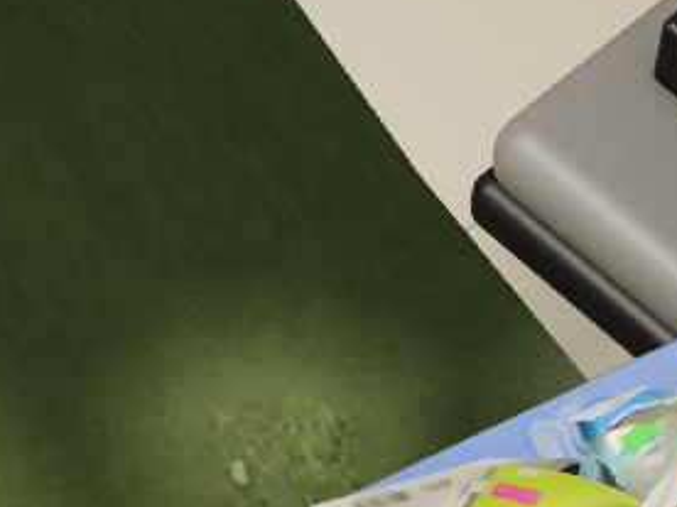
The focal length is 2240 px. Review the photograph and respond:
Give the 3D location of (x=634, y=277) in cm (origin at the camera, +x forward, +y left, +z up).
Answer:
(200.5, -26.5, -2.2)

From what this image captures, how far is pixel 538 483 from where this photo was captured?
1.151 metres

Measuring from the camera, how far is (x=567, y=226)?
2.039 metres

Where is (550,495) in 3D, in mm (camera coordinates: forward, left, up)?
(1143, -108, -123)

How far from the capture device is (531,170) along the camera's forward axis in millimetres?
2046

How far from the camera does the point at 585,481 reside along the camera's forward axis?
1.151 m

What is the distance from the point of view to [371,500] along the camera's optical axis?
3.856ft

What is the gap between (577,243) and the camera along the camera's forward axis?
204.4 centimetres

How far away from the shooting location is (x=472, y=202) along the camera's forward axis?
214.4 cm

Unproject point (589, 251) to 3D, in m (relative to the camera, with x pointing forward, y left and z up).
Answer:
(2.034, -0.229, 0.002)

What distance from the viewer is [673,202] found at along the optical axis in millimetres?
2009

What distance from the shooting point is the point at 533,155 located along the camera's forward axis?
204.4cm
